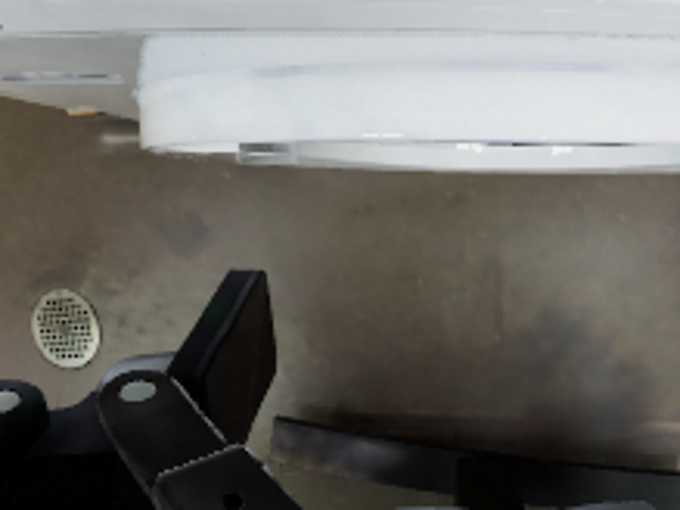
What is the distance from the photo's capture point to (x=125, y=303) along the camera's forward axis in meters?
1.237

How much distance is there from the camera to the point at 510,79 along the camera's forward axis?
33.8 cm

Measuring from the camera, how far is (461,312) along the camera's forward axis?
115.4cm

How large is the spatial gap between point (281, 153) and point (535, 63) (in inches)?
14.10

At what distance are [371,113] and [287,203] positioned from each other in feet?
2.712

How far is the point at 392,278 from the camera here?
116.6 cm

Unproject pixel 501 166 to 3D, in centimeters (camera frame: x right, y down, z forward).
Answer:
(15.9, -8.7, 77.2)

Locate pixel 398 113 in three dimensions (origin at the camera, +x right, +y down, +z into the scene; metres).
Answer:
(0.026, -0.064, 0.355)

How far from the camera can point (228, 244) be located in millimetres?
1201

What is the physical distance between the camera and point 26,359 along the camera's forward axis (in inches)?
50.24

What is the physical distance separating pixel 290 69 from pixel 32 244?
100.8 centimetres

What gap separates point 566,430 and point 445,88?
3.006ft

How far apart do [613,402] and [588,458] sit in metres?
0.095

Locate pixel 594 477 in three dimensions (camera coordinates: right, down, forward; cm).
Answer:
(35.4, 32.8, 107.9)

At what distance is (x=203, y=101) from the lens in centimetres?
41.8

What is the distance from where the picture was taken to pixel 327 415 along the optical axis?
1.200 metres

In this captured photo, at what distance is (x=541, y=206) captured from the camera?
112.3 cm
